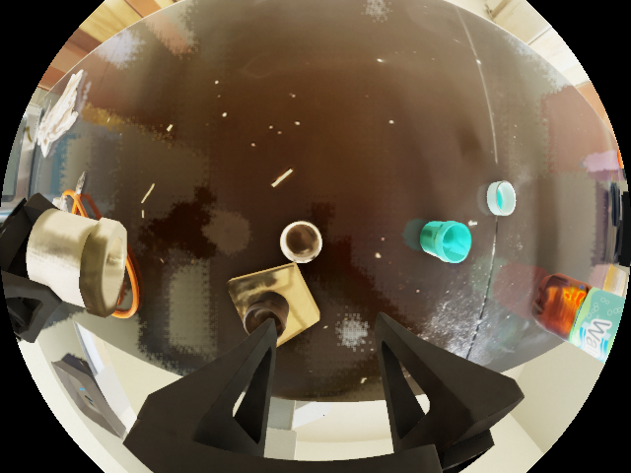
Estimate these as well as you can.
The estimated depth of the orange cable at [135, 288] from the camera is 19.9 cm.
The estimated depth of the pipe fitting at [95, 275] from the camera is 6.7 cm.
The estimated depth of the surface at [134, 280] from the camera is 19.9 cm.
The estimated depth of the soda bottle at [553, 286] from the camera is 16.2 cm.
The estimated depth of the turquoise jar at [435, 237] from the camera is 16.0 cm.
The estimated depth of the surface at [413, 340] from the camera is 6.7 cm.
